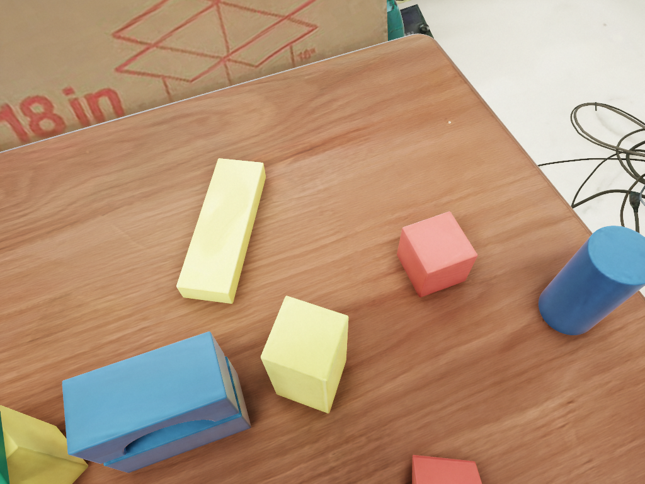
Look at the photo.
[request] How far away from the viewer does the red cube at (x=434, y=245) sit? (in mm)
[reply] The camera is 252 mm from the red cube at (x=434, y=245).
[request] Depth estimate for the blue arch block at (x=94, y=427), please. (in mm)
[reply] The depth is 182 mm.
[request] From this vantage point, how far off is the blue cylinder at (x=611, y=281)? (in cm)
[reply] Around 20.6 cm.
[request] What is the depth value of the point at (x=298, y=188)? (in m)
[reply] 0.310 m or so.
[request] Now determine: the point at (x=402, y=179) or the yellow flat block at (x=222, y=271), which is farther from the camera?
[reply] The point at (x=402, y=179), it's more distant.
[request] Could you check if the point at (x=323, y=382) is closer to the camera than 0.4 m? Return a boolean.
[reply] True
